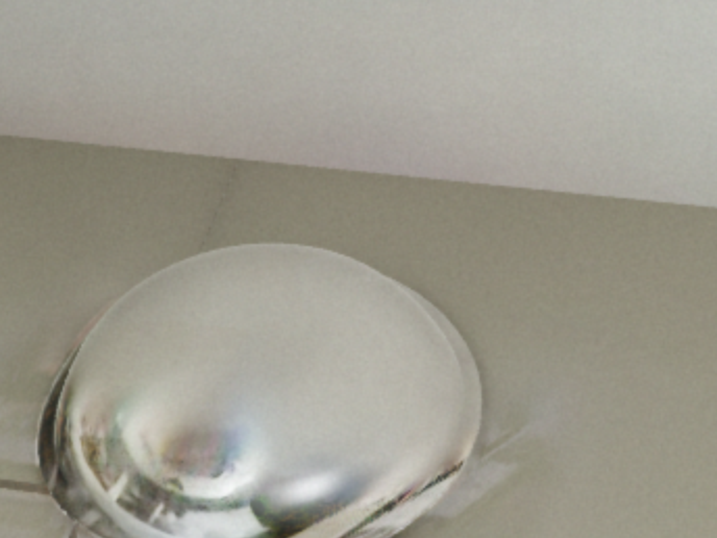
The distance separating the domed steel cover at (328,426) and point (269,493) is roughly seven centimetres.
The distance of point (313,359) from point (78,459) is about twenty centimetres.
Measured from the camera, the domed steel cover at (328,426) is one hundred twenty-seven centimetres away.
In the real scene, point (324,426) and point (394,334) are separated by eleven centimetres, point to point.
Point (394,334) lies at roughly one hundred thirty-five centimetres from the camera.
The range from the camera to point (324,426) is one hundred twenty-seven centimetres.
Point (432,315) appears at a camera distance of one hundred forty-six centimetres.
